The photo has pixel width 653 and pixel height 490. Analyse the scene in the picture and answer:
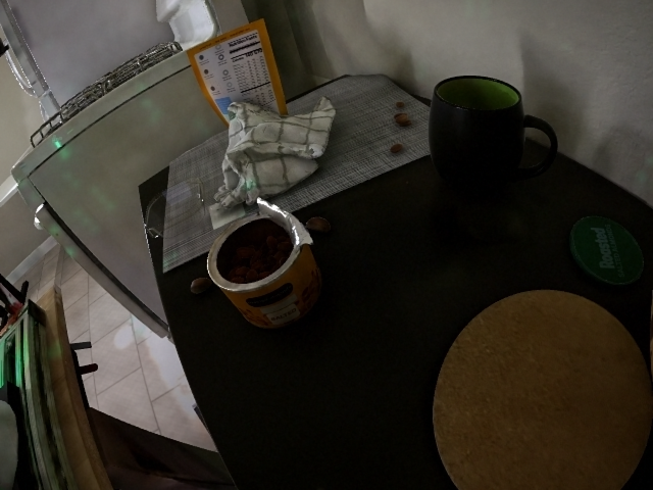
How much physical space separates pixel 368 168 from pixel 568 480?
37.4 centimetres

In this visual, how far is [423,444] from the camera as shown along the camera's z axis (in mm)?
180

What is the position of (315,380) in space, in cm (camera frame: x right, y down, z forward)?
(-0.8, 10.3, 23.1)

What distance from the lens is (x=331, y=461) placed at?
18.6cm

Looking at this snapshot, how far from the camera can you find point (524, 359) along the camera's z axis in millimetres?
190

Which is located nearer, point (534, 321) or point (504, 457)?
point (504, 457)

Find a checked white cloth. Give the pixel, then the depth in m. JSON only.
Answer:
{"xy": [269, 140], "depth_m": 0.385}

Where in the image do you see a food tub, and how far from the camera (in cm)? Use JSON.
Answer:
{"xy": [289, 284], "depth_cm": 23.9}

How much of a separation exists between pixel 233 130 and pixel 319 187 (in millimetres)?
161

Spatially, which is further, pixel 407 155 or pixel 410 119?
pixel 410 119

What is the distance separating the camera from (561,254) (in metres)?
0.24

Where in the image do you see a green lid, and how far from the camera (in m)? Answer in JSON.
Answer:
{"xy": [604, 256], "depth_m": 0.222}

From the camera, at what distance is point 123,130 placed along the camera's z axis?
1.850 feet

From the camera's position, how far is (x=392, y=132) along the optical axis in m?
0.44

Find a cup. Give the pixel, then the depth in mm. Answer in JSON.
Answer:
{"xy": [476, 150], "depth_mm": 257}

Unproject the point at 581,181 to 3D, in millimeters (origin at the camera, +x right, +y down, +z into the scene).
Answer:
(305, -76, 295)

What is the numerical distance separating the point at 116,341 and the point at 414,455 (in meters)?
1.53

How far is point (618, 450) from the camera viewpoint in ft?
0.39

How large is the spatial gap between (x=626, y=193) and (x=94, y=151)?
92.1cm

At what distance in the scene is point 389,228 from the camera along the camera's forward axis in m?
0.32

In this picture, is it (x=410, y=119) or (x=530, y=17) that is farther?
(x=410, y=119)
